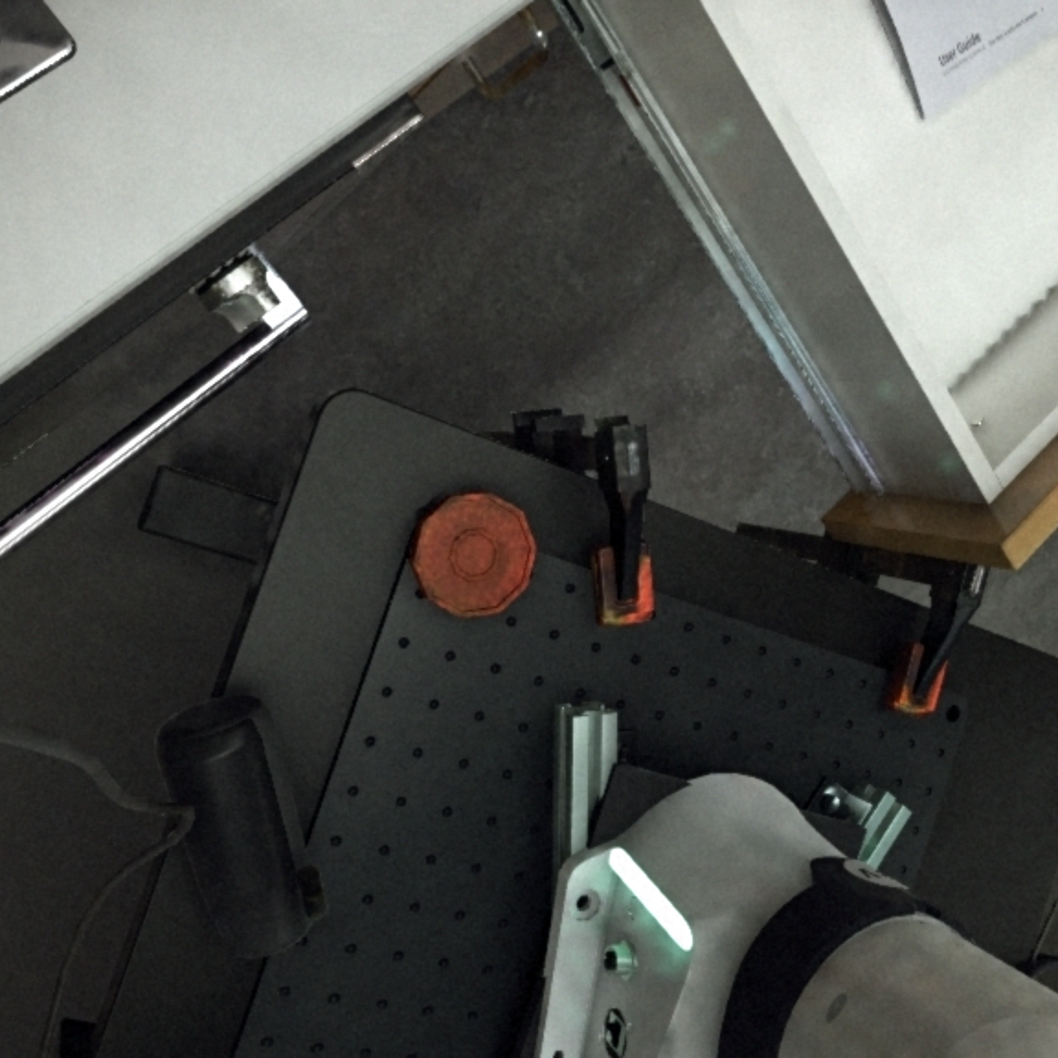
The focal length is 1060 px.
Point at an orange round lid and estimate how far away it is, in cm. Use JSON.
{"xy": [491, 561], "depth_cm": 52.5}
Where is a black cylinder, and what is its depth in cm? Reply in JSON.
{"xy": [258, 862], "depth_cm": 45.8}
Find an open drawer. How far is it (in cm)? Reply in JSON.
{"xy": [897, 243], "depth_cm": 65.3}
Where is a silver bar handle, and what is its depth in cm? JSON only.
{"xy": [287, 322], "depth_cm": 63.9}
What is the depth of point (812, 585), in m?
0.624
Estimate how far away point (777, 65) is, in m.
0.608
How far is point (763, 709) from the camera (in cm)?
60.6
